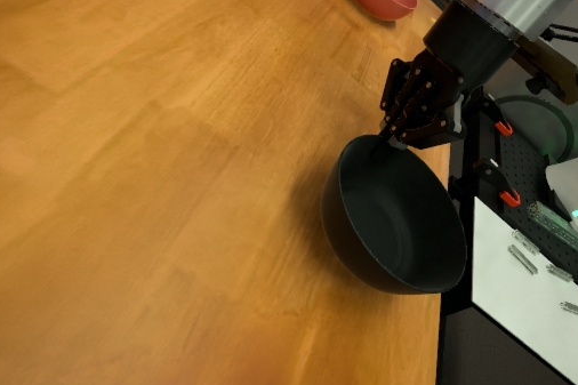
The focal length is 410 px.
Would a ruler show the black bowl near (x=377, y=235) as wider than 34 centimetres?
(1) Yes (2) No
(2) No

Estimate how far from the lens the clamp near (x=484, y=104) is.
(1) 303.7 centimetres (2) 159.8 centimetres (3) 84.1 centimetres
(3) 84.1 centimetres

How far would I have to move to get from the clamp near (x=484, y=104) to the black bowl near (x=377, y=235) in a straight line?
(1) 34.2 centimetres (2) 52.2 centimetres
(2) 52.2 centimetres

